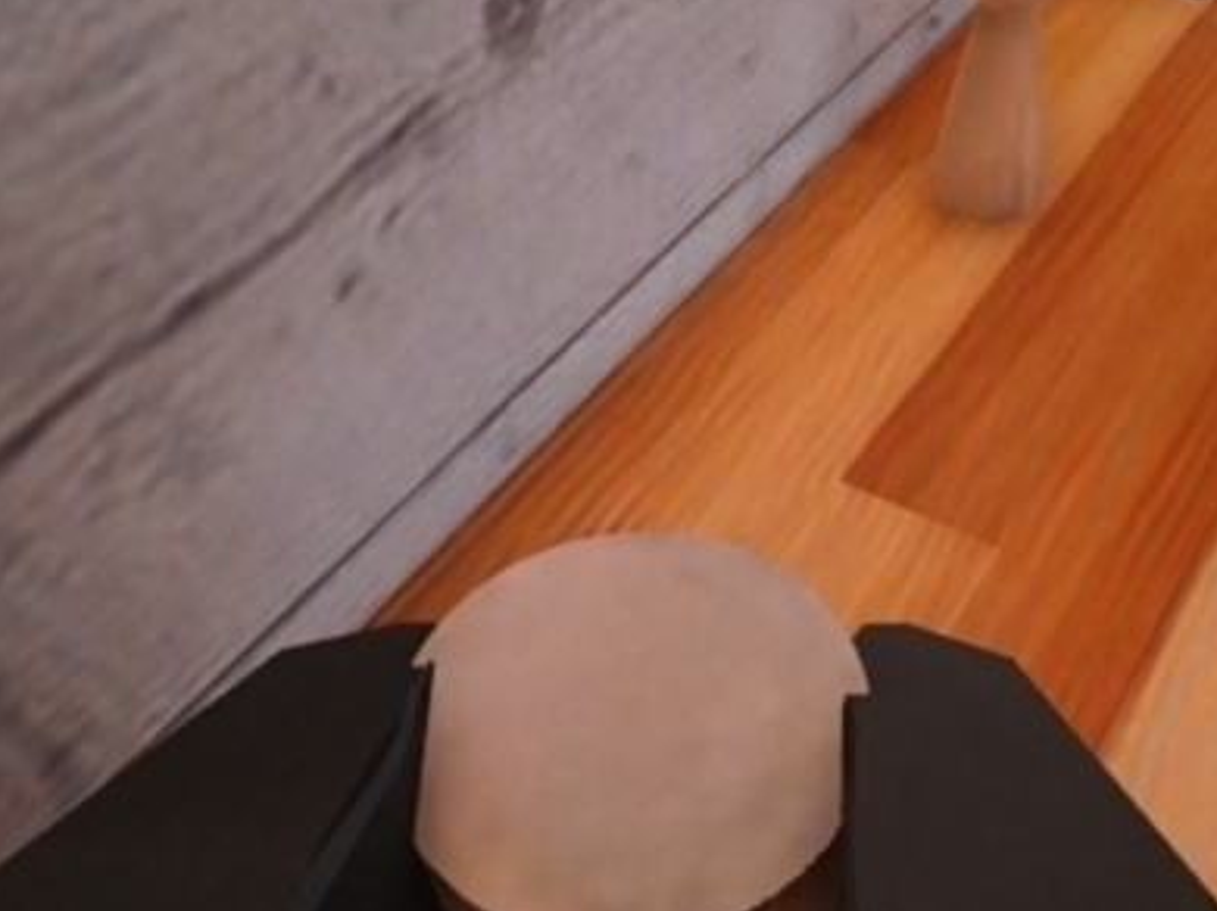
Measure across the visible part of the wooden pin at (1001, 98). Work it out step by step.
Physical span ≈ 1.8 cm
Edge pixels: (952, 94), (1045, 102)
Span in pixels = sqrt((1045 - 952)^2 + (102 - 94)^2) = 93 px
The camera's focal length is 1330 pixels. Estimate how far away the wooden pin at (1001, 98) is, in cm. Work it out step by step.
Distance = focal length * physical span / span in pixels = 1330 * 1.8 / 93 = 25.7 cm
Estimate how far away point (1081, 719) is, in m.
0.197
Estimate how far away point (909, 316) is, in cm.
25.6
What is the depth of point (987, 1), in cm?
24.3
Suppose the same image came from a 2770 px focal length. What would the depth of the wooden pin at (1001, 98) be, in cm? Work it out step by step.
Distance = focal length * physical span / span in pixels = 2770 * 1.8 / 93 = 53.6 cm
